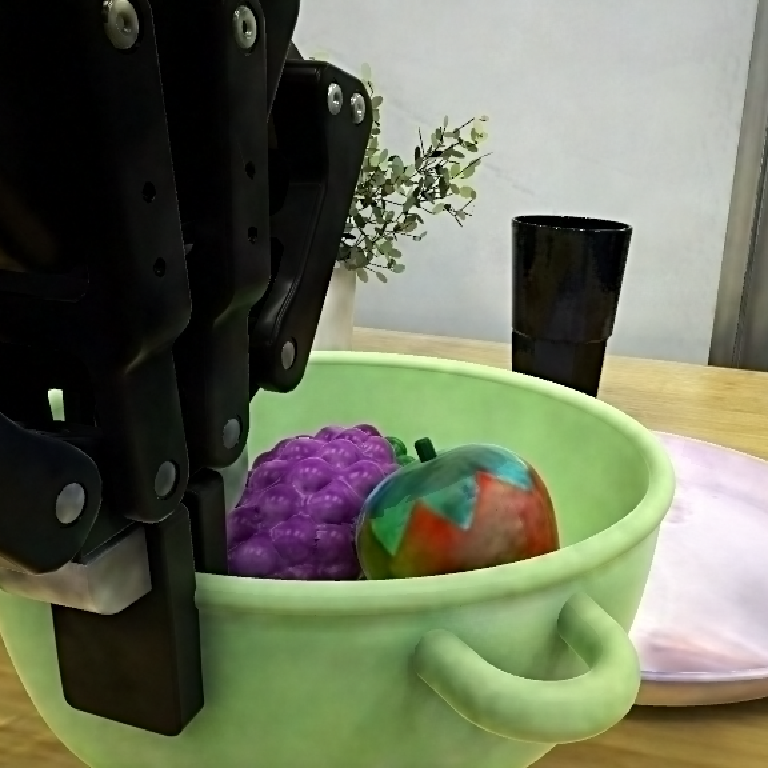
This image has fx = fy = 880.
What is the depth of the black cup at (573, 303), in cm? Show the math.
Physical size ≈ 6.4 cm
Endpoints: (512, 291), (615, 311)
Apparent size = √((615 - 512)² + (311 - 291)²) = 105 px
Depth = focal length × physical size / apparent size = 880 × 6.4 / 105 = 53.6 cm
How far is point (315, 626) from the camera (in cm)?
13.6
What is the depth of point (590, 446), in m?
0.241
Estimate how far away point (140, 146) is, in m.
0.098
